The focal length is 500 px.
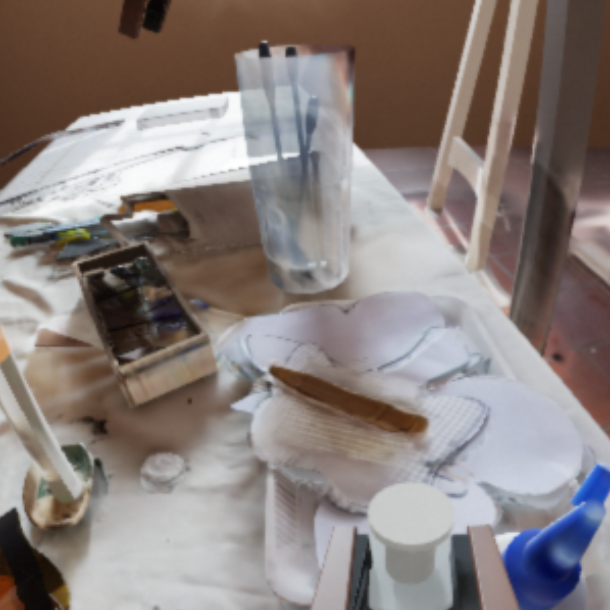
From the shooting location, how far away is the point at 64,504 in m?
0.32

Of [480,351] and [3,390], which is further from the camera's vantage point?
[480,351]

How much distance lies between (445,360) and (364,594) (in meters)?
0.34

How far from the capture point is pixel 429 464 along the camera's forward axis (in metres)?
0.31

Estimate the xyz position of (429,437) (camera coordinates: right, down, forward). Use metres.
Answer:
(0.084, 0.093, 0.330)

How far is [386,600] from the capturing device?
77 millimetres

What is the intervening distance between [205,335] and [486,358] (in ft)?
0.79

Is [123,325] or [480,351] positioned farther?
[123,325]

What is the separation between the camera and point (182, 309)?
466mm

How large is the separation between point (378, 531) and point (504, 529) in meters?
0.26

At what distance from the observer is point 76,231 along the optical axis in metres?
0.68

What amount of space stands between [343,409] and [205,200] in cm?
34.7

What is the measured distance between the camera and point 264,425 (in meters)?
0.36

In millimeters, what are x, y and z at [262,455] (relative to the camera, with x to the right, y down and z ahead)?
(-31, 103, 333)

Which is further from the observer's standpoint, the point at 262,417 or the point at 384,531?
the point at 262,417

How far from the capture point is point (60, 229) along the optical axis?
0.68 m

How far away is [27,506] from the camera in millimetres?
313
